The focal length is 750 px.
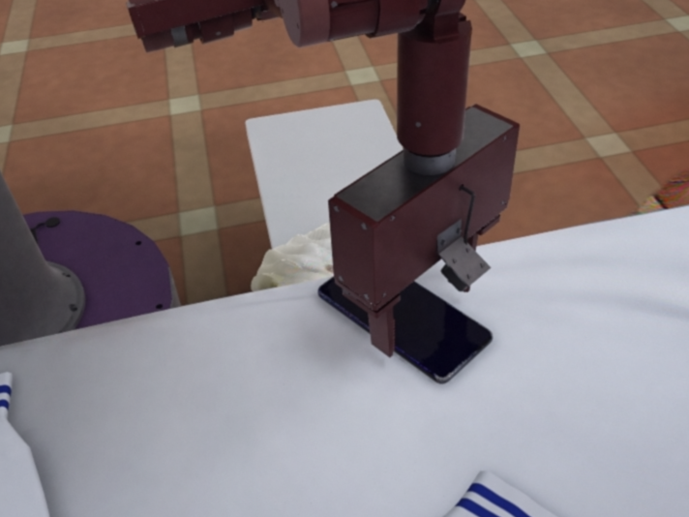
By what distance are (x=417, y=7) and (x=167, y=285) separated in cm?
98.7

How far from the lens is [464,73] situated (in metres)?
0.47

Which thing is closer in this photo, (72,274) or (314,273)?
(314,273)

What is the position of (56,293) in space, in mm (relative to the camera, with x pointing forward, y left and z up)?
(1255, 483, -59)

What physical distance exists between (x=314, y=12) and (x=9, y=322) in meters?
0.96

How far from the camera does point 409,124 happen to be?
498 mm

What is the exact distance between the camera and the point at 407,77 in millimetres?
476

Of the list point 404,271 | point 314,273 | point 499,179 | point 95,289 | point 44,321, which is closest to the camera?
point 404,271

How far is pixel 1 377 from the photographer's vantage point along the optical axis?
2.114 feet

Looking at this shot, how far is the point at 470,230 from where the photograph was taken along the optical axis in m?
0.59

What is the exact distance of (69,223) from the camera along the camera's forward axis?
4.787 feet

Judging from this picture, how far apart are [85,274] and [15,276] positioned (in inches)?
7.85

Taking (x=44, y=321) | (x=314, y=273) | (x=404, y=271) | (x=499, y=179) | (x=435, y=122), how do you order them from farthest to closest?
(x=44, y=321) > (x=314, y=273) > (x=499, y=179) > (x=404, y=271) > (x=435, y=122)

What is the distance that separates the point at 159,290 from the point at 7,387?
26.85 inches

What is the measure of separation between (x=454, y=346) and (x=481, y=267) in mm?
102

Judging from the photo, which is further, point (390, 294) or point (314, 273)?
point (314, 273)

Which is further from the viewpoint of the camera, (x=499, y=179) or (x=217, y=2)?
(x=217, y=2)

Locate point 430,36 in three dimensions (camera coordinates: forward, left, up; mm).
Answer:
(457, -52, 136)

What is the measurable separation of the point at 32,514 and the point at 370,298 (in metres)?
0.29

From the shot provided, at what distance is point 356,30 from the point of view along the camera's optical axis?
42.7 cm

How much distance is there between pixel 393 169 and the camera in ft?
1.75

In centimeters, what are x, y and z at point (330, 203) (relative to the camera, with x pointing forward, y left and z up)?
(51.3, 1.0, 3.7)

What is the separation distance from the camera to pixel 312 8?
1.327 feet
